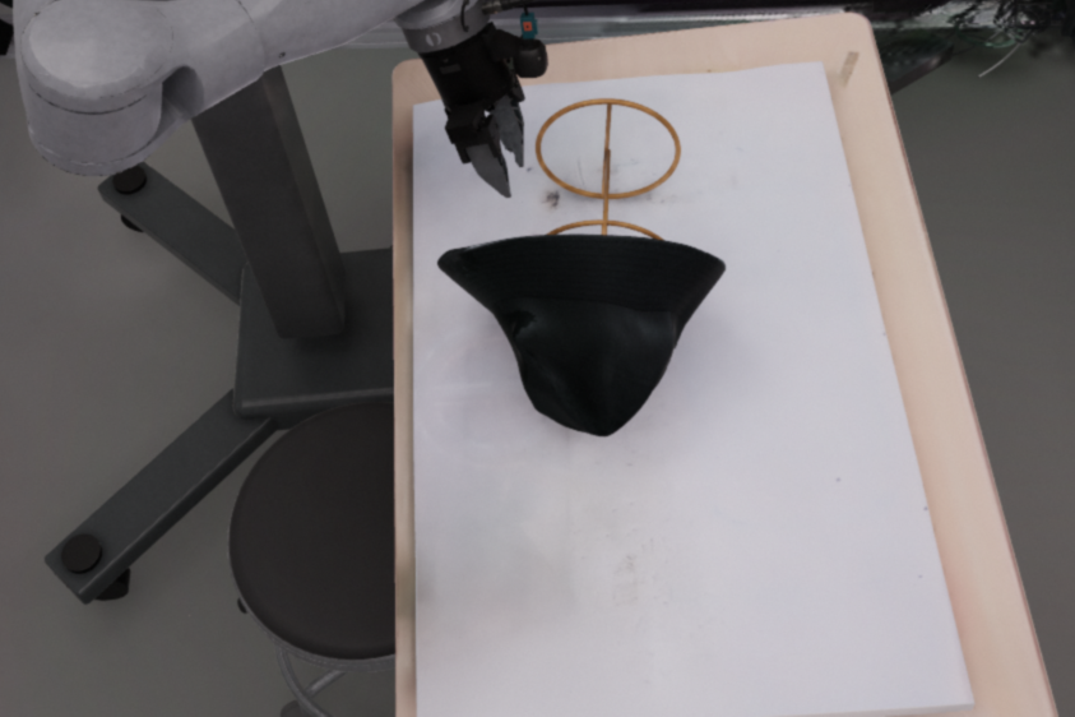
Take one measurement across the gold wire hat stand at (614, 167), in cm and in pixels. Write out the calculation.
Actual size ≈ 15.3 cm
Edges: (539, 164), (674, 170)
Size in the image = sqrt((674 - 539)^2 + (170 - 164)^2) = 135 px
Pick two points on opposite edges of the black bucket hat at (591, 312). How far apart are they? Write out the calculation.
Actual size ≈ 22.3 cm
Edges: (476, 245), (670, 359)
Size in the image = sqrt((670 - 476)^2 + (359 - 245)^2) = 225 px
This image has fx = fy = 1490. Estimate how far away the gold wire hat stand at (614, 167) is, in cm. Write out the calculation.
Depth = focal length * actual size / size in the image = 1490 * 15.3 / 135 = 168.9 cm
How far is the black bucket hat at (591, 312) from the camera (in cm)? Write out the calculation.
Depth = focal length * actual size / size in the image = 1490 * 22.3 / 225 = 147.7 cm
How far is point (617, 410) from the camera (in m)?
1.456
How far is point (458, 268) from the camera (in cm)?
148.4
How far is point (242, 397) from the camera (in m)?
2.186
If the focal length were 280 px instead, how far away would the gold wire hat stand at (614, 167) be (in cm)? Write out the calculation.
Depth = focal length * actual size / size in the image = 280 * 15.3 / 135 = 31.7 cm
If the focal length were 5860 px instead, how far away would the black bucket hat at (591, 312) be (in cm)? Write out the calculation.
Depth = focal length * actual size / size in the image = 5860 * 22.3 / 225 = 580.8 cm
